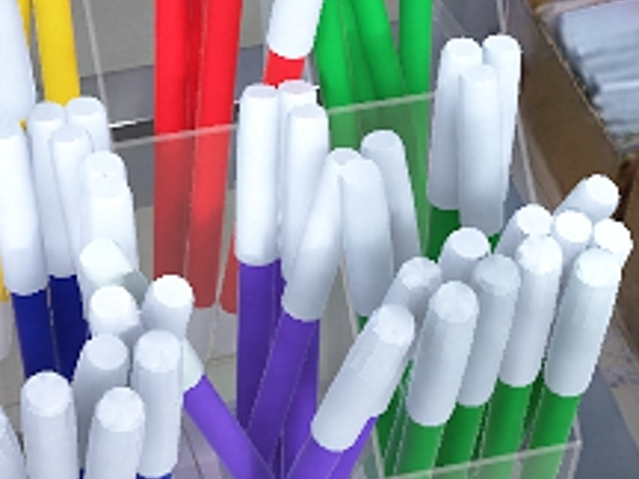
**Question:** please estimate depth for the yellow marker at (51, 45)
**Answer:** Around 32.4 cm.

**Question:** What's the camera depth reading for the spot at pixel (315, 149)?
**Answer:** Roughly 29.5 cm.

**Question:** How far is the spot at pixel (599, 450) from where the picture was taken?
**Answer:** 40.8 cm or so.

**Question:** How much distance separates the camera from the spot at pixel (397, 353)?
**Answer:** About 26.0 cm.

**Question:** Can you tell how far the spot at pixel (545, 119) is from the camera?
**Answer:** It's about 184.3 cm away.

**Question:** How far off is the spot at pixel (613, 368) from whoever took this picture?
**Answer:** Its depth is about 172.7 cm.

